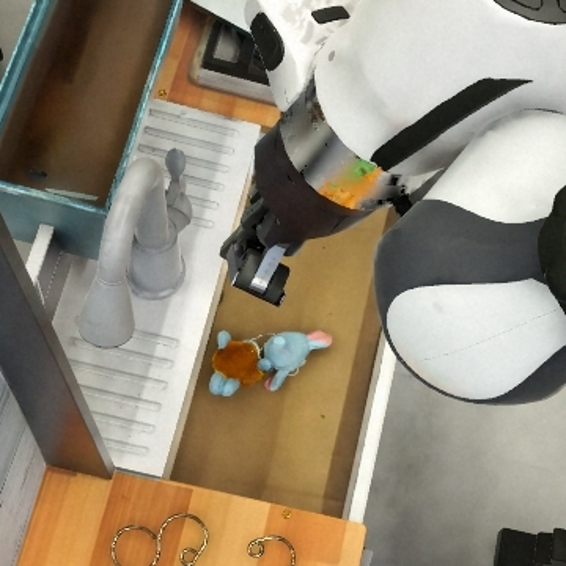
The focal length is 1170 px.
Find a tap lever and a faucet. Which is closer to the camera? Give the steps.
Tap lever: at (173, 197), depth ≈ 91.7 cm
Faucet: at (115, 330), depth ≈ 78.4 cm
Depths: 78.4 < 91.7
Closer to the camera: faucet
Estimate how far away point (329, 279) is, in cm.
107.9
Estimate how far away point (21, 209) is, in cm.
83.5
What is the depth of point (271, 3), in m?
0.60
